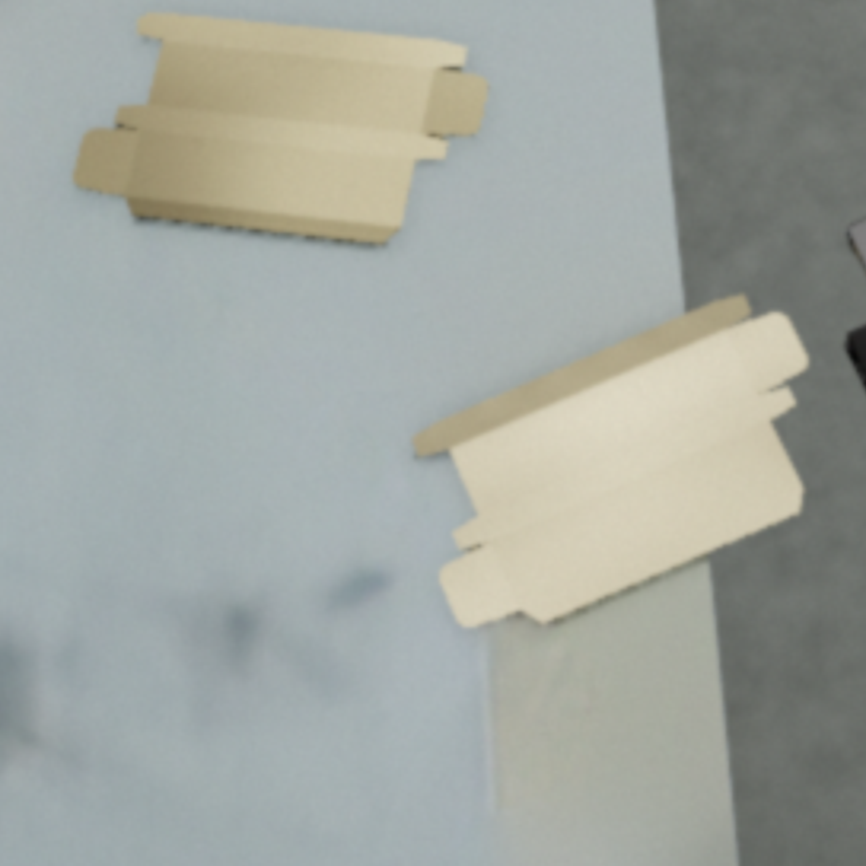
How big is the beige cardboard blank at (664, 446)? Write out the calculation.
Real span ≈ 12.4 cm
Edges: (455, 537), (792, 391)
Apparent span = √((792 − 455)² + (537 − 391)²) = 367 px
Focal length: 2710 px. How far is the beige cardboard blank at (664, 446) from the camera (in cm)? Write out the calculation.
Depth = focal length × real span / apparent span = 2710 × 12.4 / 367 = 91.6 cm
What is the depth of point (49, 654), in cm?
92.3
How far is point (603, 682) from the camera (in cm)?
89.1
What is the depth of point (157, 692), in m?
0.91
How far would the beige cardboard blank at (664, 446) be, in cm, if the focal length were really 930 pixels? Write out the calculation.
Depth = focal length × real span / apparent span = 930 × 12.4 / 367 = 31.4 cm
